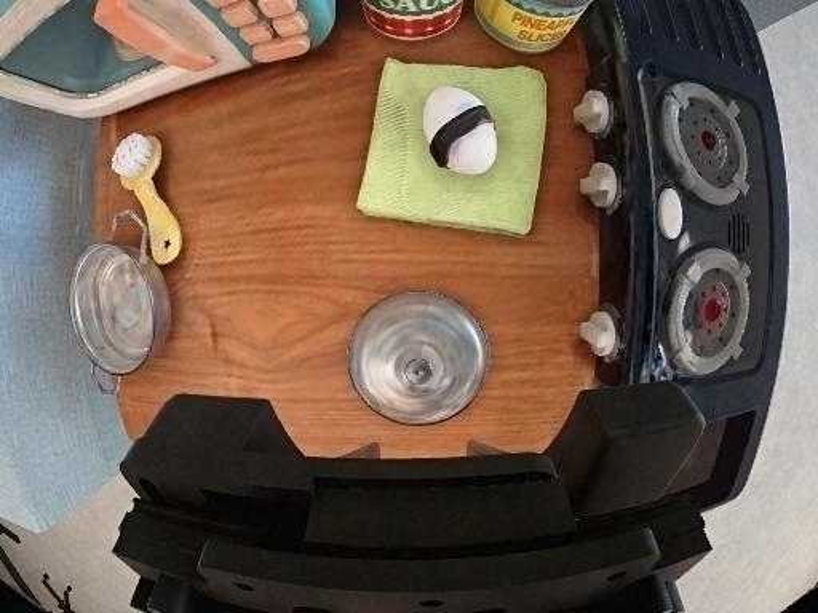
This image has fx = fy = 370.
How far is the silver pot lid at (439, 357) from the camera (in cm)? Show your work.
Physical span ≈ 9.2 cm
Edges: (347, 357), (490, 357)
Apparent span = 490 - 347 = 143 px
Depth = focal length * physical span / apparent span = 370 * 9.2 / 143 = 23.8 cm
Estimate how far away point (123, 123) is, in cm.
21.2
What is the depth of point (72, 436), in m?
0.313
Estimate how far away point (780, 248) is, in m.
0.178
